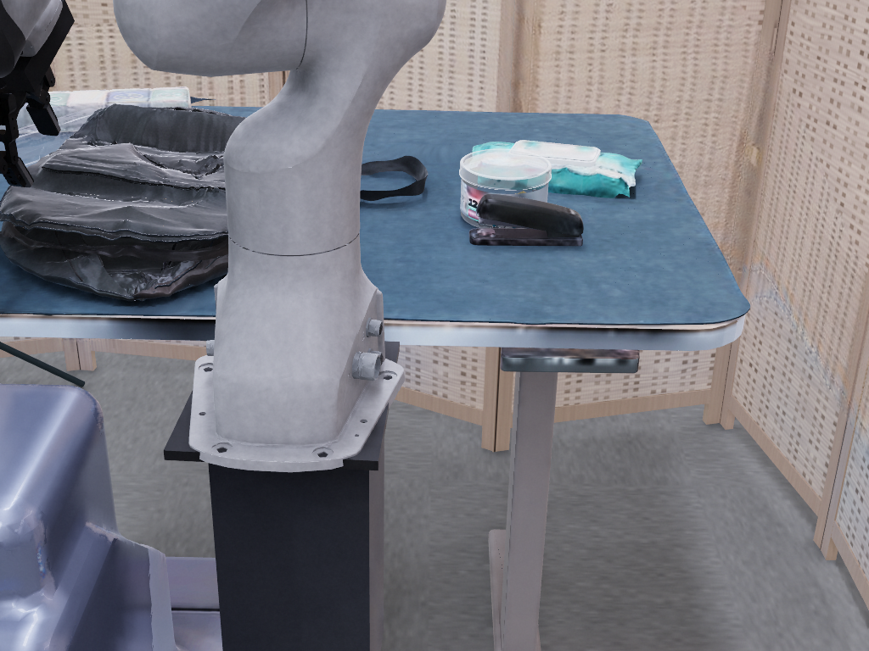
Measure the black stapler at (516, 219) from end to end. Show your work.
True size ≈ 11.6 cm
Opposite edges: (478, 219), (582, 219)
Size in pixels = 582 - 478 = 104 px
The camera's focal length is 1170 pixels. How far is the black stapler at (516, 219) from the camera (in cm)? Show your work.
Distance from the camera = focal length · true size / size in pixels = 1170 · 11.6 / 104 = 130.5 cm
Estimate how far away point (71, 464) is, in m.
0.901
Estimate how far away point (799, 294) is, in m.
2.073
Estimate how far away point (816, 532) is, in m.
2.069
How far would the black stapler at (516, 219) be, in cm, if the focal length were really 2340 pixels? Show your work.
Distance from the camera = focal length · true size / size in pixels = 2340 · 11.6 / 104 = 261.0 cm
